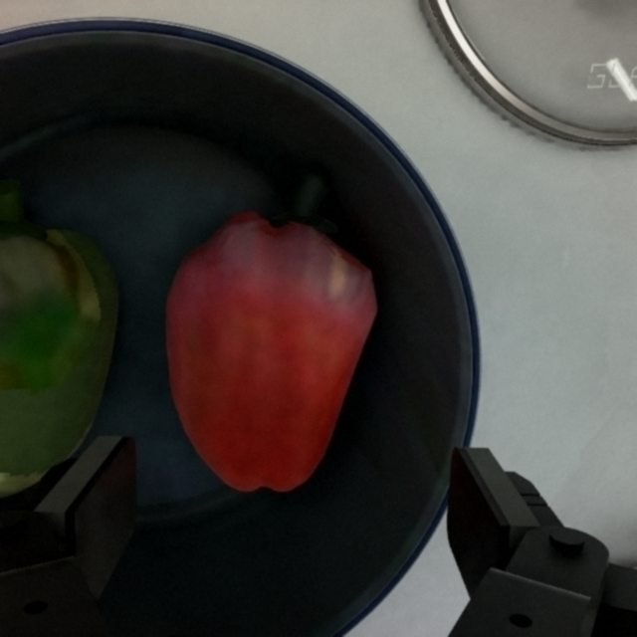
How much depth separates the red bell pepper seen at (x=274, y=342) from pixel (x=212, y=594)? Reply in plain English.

Something like 3.0 cm.

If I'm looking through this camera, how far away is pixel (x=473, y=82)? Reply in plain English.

Around 25.1 cm.

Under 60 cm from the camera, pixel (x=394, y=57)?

Yes

